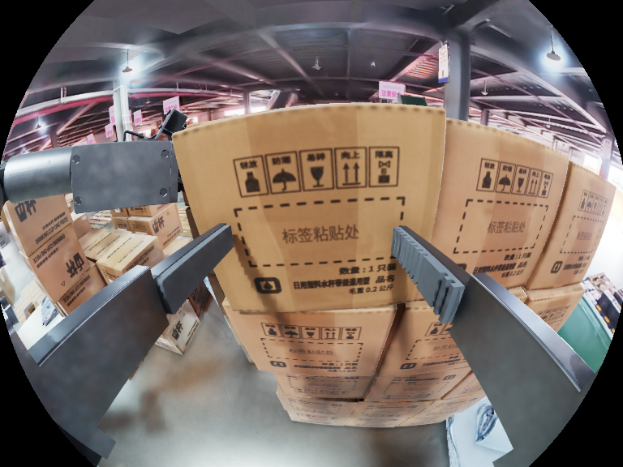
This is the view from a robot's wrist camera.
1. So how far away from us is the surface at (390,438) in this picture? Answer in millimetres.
340mm
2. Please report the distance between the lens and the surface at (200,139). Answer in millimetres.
84mm
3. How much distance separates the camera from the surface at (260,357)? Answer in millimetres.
189mm
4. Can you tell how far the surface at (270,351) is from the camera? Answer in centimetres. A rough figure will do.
18cm
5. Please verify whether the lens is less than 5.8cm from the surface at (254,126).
no
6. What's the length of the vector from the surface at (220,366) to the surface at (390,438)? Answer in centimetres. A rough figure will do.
50cm
